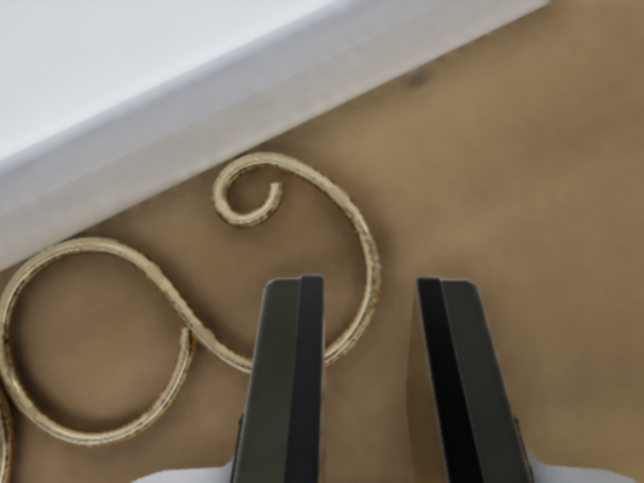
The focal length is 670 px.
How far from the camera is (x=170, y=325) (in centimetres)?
11.8

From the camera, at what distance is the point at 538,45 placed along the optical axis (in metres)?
0.118

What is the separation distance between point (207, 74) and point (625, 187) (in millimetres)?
113

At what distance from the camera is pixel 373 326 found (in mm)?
117

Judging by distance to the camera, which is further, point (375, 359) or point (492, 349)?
point (375, 359)

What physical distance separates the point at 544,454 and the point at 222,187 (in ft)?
0.236

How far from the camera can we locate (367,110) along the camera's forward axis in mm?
117

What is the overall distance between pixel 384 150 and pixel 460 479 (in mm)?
71

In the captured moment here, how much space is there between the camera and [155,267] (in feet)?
0.378

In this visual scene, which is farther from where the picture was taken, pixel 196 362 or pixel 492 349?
pixel 196 362

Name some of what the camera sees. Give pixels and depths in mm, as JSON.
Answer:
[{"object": "curled gold wire", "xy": [187, 354], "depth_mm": 114}]

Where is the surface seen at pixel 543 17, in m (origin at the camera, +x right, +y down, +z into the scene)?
(0.039, -0.039, 0.118)

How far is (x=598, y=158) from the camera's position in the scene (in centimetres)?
11.7

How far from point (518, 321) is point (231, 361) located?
0.050 m

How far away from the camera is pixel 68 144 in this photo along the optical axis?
0.019 metres

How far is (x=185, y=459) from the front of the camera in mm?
118

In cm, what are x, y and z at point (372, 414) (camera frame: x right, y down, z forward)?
(0.9, 3.0, 11.7)
